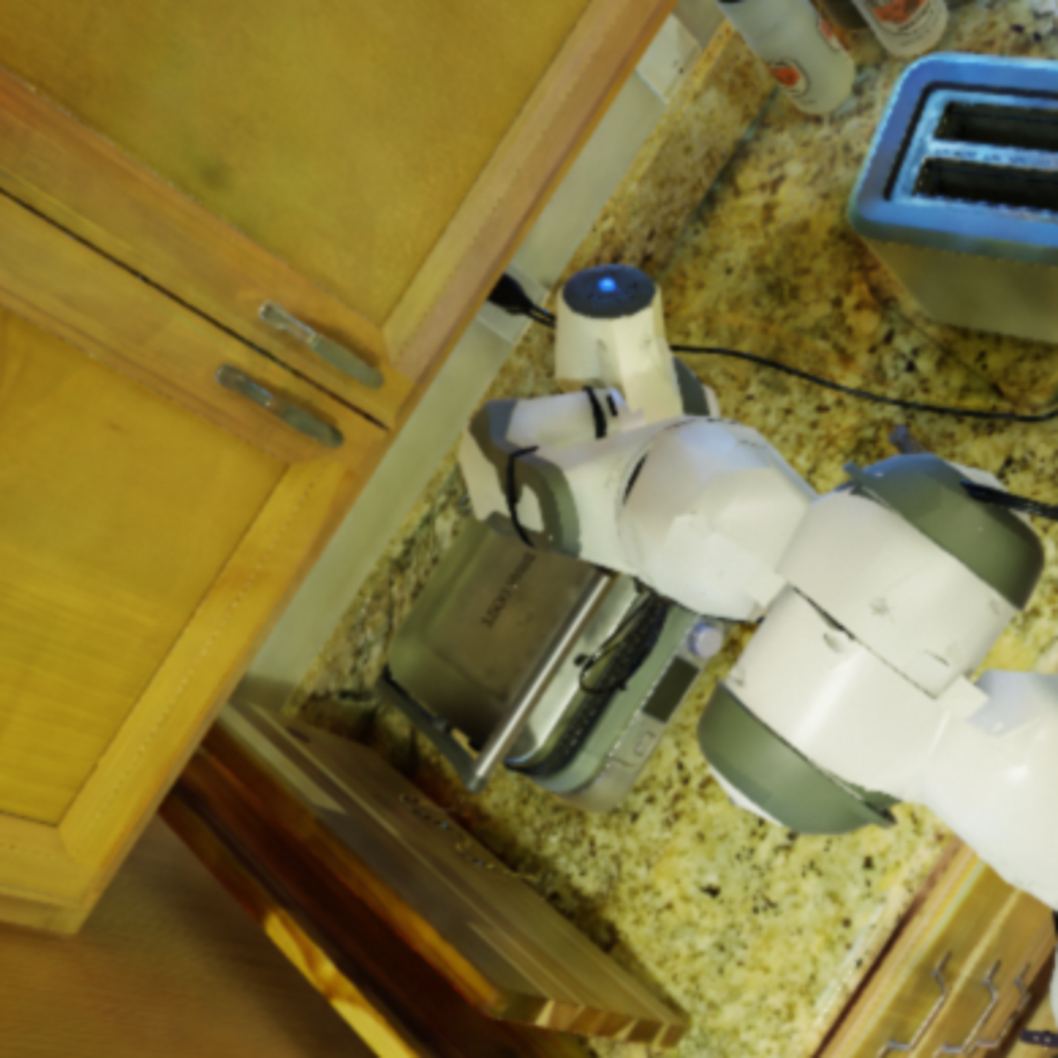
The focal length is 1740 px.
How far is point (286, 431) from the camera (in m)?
1.224
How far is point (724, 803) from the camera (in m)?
1.646
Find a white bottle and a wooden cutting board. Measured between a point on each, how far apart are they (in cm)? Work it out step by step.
White bottle: at (822, 69), depth ≈ 176.5 cm
Wooden cutting board: at (558, 972), depth ≈ 147.0 cm
Difference across the image ≈ 89.2 cm
Depth difference = 176.5 − 147.0 = 29.5 cm
Distance = √(difference across the image² + depth difference²) = √(89.2² + 29.5²) = 94.0 cm
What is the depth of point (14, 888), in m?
1.245
